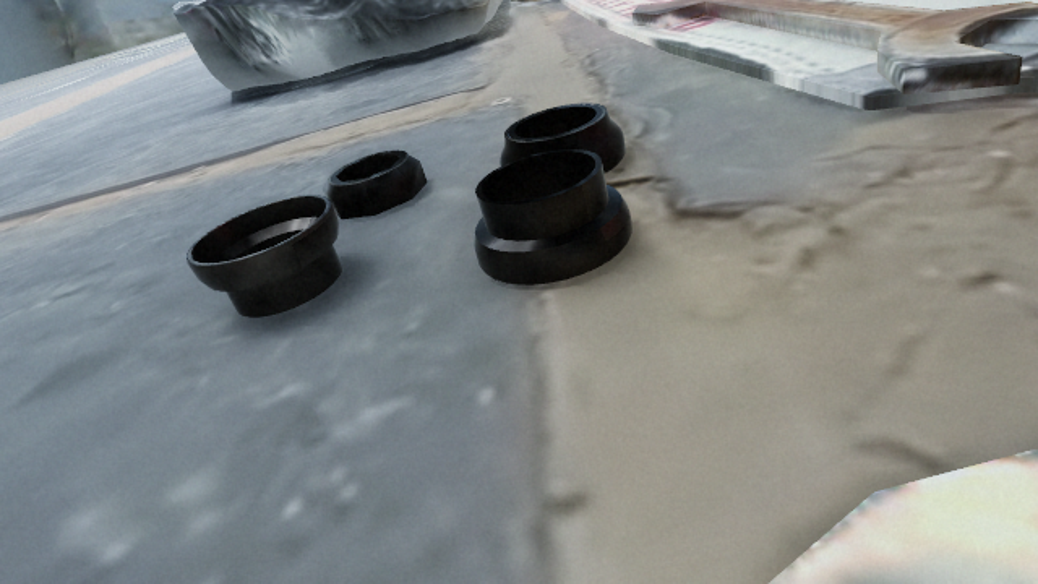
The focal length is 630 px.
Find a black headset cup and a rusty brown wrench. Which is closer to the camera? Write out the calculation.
Black headset cup: at (544, 237), depth: about 13.8 cm
Rusty brown wrench: at (949, 62), depth: about 16.0 cm
Depths: 13.8 < 16.0
Answer: black headset cup
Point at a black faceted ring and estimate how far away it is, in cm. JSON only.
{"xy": [399, 177], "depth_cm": 20.4}
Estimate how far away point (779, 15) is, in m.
0.25
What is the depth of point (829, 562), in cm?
6.3
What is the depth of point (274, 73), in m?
0.49
